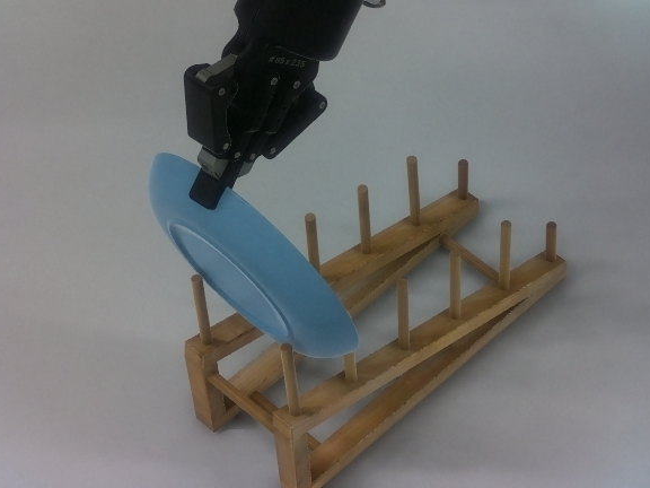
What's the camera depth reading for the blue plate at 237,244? 4.8 ft.
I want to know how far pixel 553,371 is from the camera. 5.6 ft.
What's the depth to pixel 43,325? 5.8 ft.
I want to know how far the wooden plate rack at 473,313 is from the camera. 5.6 ft.
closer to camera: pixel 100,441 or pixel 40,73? Pixel 100,441.
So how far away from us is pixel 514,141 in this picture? 6.2 ft.
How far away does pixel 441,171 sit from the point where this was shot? 6.1 ft.
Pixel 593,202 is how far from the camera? 6.0 ft.
